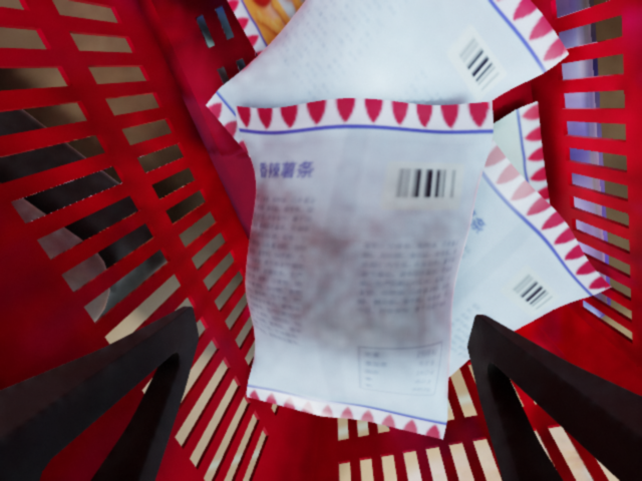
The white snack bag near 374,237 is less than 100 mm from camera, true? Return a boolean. false
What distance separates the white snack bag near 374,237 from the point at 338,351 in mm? approximately 49 mm
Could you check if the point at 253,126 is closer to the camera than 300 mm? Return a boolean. true
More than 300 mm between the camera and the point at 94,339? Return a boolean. false
